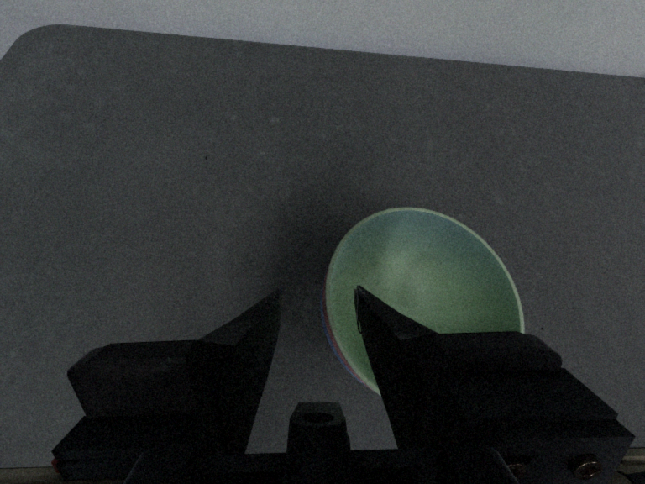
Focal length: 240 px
**What's the distance from my viewpoint to point 506,206, in millimetres?**
358

**distance from camera to point 133,333, in millimetres?**
247

**Estimate, in the real 3D scene, the distance from point 376,48 to point 133,333. Answer in millimetres.**
606

**Does point 66,294 or point 630,306 sit farther from the camera?**
point 630,306

**Looking at this photo, what's the depth of point 376,48, in millimetres?**
469

**Could you estimate how far point 101,83 is from the camera, in millimetres?**
371

**Tell me the distance between the camera and point 18,87. Answer in millimetres.**
353

